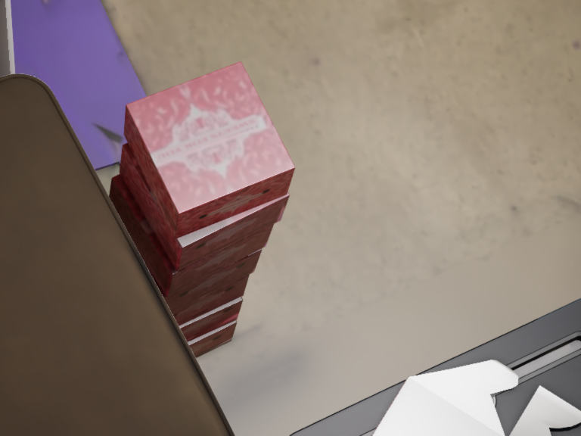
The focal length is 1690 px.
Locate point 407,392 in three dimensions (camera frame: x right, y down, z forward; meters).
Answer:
(0.144, 0.214, 2.076)

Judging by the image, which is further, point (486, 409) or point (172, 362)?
point (486, 409)

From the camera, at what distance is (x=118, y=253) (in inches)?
73.00

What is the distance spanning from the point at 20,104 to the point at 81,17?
1.970 feet

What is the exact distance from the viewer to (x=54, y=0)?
2.493 m

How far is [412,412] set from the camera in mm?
2068

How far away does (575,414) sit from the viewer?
2.078 m

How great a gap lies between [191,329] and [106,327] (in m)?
0.397

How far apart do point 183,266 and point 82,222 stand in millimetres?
143

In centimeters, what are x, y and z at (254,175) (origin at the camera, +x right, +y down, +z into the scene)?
(-3.9, -4.6, 183.6)

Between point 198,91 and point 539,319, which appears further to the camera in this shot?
point 539,319

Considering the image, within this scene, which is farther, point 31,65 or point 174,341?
point 31,65

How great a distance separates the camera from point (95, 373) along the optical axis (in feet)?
5.872

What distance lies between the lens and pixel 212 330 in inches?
88.93

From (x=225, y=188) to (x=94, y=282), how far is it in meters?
0.175

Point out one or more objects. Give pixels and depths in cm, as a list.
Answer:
- patterned box (225,130): 185.2 cm

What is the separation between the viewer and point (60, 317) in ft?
5.928

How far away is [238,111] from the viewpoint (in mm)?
1862
